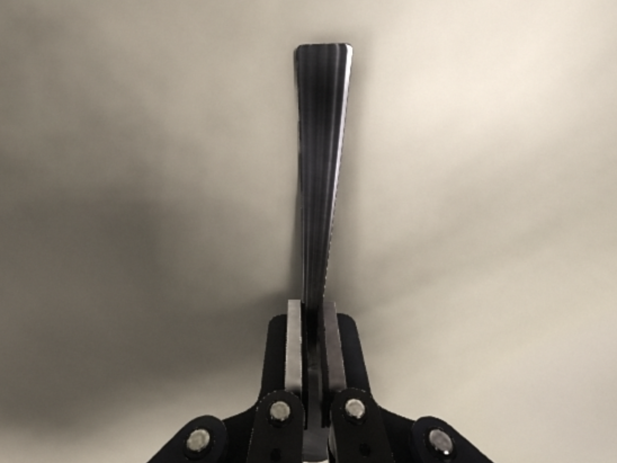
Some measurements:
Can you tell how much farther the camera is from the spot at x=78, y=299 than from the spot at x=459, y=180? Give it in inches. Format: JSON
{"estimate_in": 0.8}
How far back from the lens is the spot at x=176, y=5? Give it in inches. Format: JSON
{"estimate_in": 2.8}
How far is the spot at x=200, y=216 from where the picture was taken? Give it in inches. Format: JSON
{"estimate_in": 3.8}
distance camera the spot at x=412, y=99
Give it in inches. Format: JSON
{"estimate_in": 3.2}
